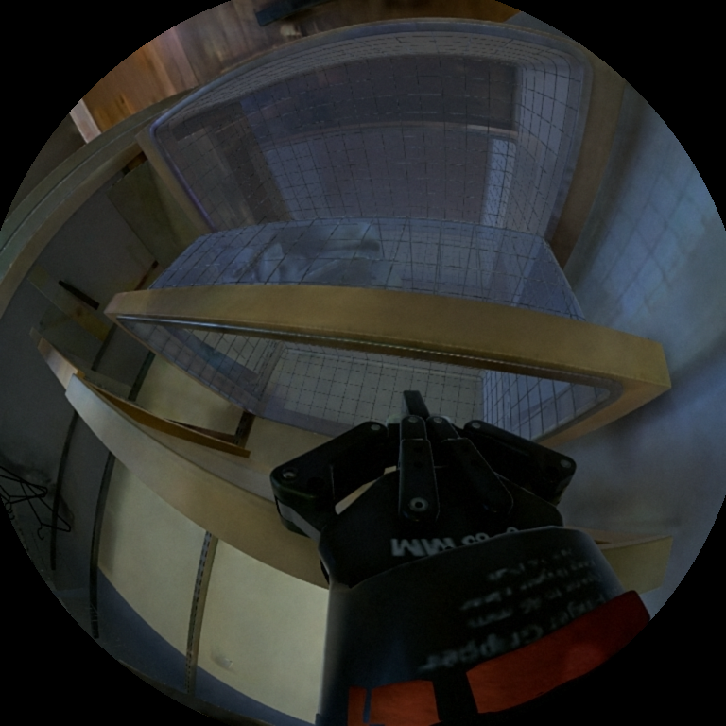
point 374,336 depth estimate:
14.1 centimetres
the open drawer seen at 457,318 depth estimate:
13.7 centimetres
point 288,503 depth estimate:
8.1 centimetres
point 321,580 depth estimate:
8.9 centimetres
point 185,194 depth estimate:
30.4 centimetres
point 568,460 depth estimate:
8.4 centimetres
